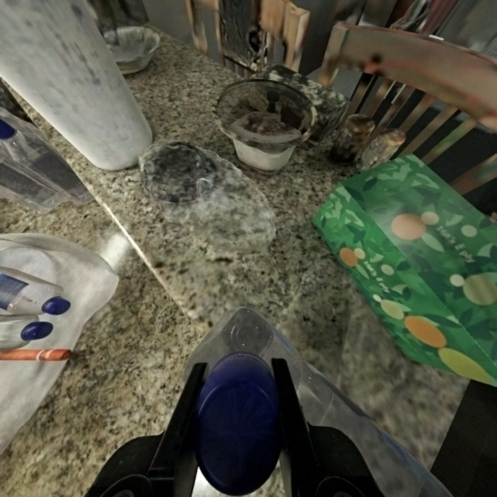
The sideways correction needed to align the end effector with the green box at (393, 212) is 6in right.
The vertical component of the green box at (393, 212)'s offset from the gripper axis, in the wrist image, is 4in up.
To be level with the green box at (393, 212), the gripper must still advance 4in.
